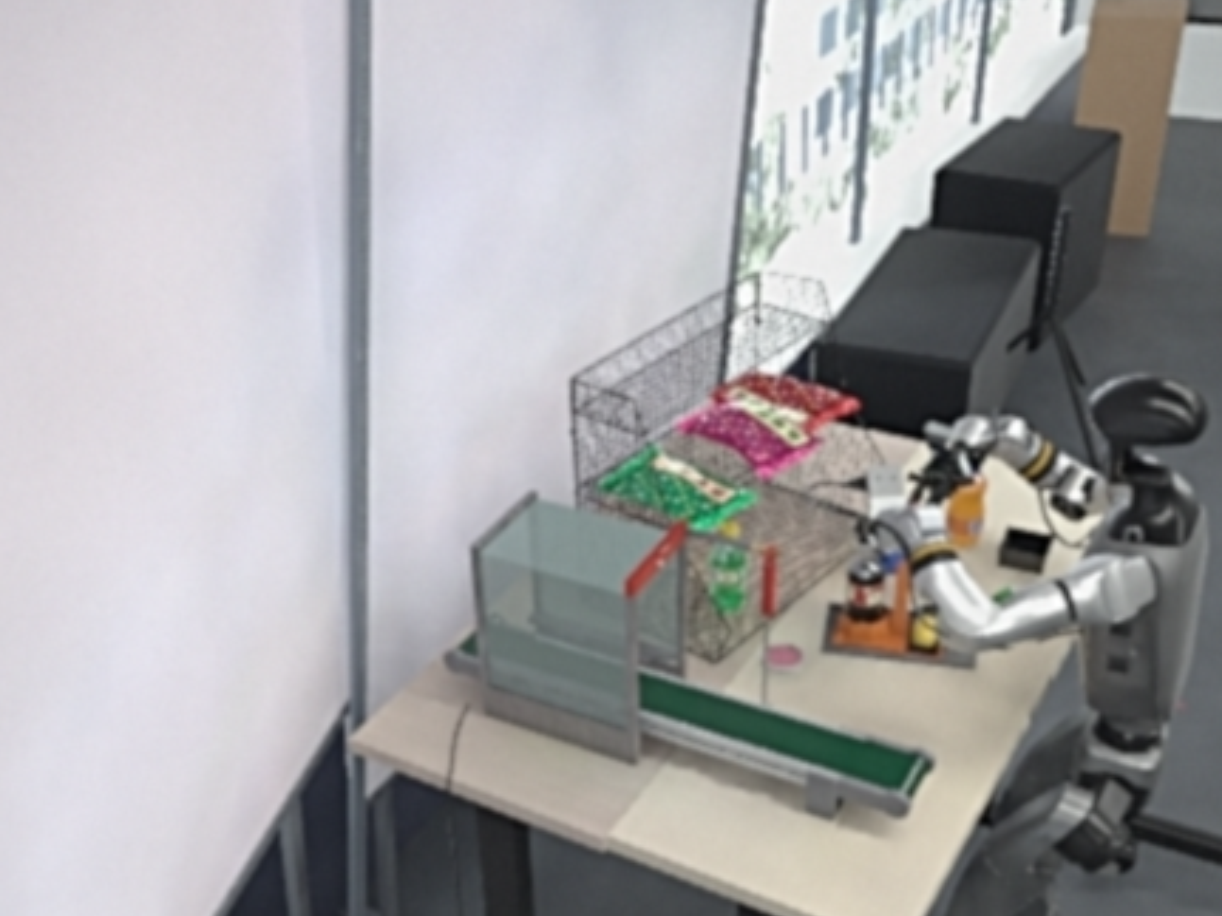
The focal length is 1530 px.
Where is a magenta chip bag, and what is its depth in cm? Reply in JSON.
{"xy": [772, 443], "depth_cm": 238.6}
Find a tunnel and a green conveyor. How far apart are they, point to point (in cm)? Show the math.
Tunnel: pixel (534, 611), depth: about 210.0 cm
Green conveyor: pixel (730, 718), depth: about 209.7 cm
Difference in the image plane: about 30.6 cm
Depth difference = 210.0 - 209.7 = 0.3 cm
Straight-line distance = sqrt(difference in the image plane^2 + depth difference^2) = sqrt(30.6^2 + 0.3^2) = 30.6 cm
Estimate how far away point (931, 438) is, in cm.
223.1
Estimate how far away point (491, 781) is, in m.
2.139
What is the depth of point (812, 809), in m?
2.028
